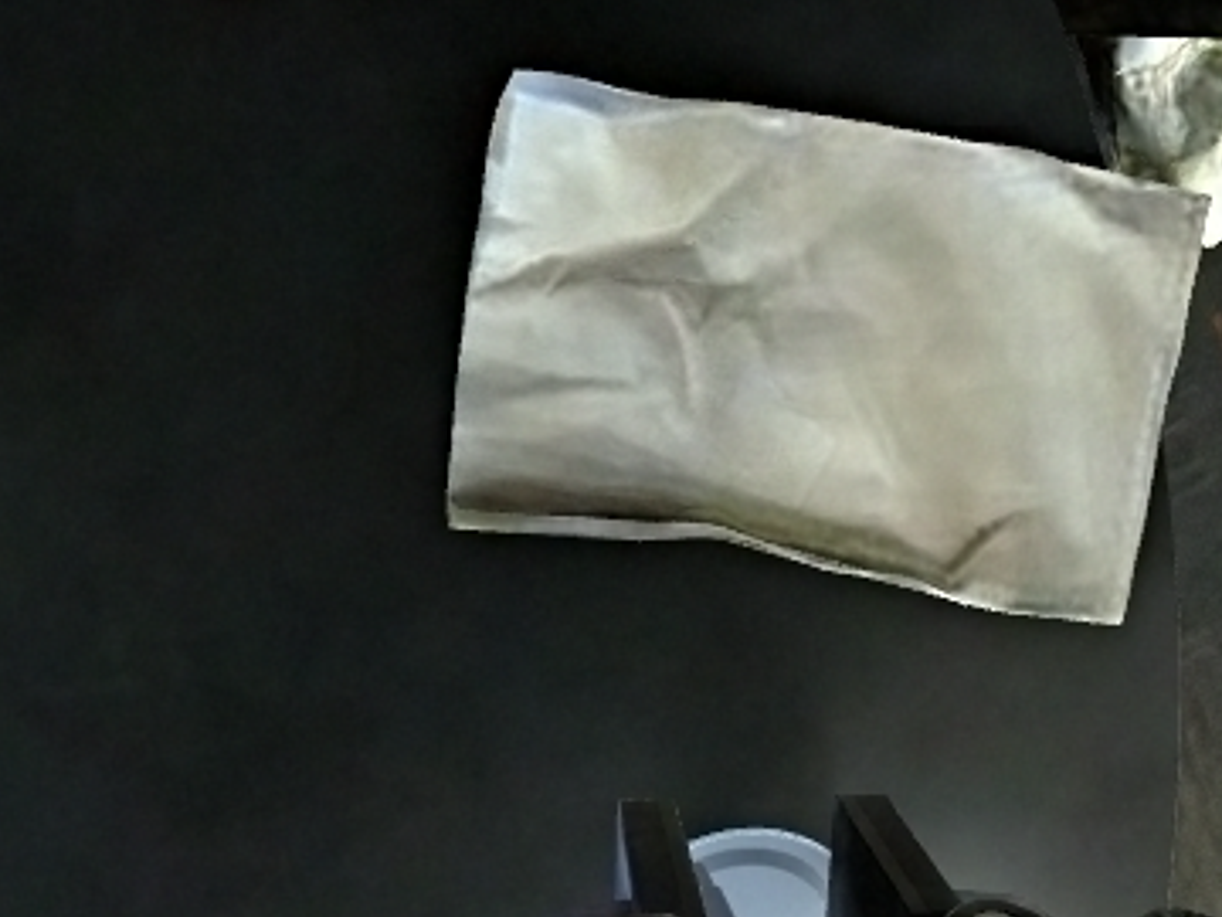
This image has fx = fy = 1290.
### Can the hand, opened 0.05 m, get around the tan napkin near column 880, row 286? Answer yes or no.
No.

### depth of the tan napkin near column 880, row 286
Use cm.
26.3 cm.

